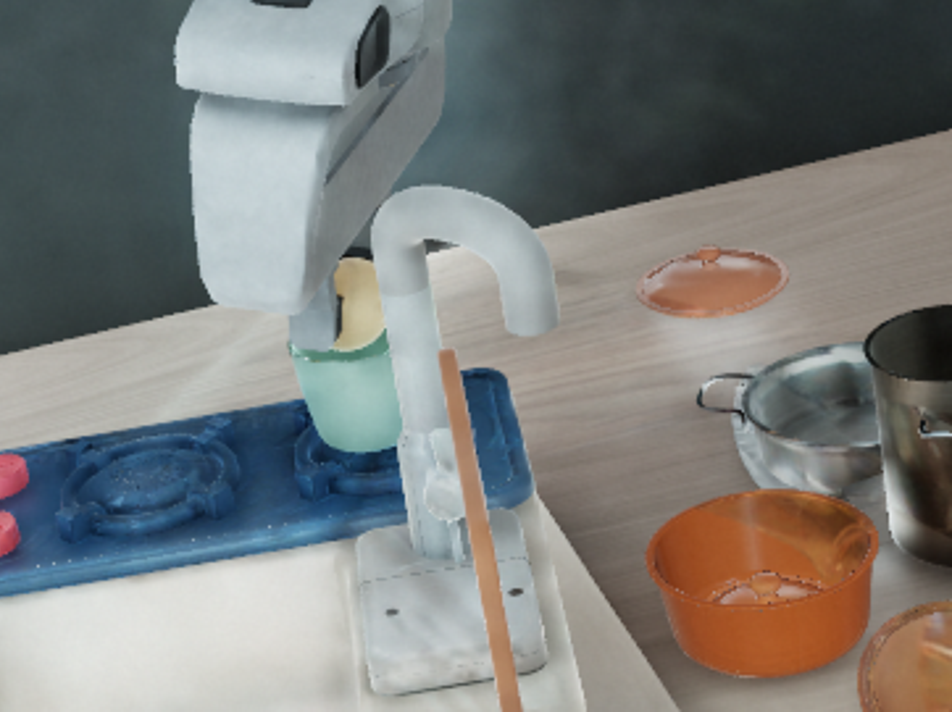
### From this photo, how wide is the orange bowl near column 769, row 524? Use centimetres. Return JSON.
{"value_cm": 8}

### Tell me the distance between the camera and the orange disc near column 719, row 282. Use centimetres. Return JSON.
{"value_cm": 137}

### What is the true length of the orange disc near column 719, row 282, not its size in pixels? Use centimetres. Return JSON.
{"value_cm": 8}

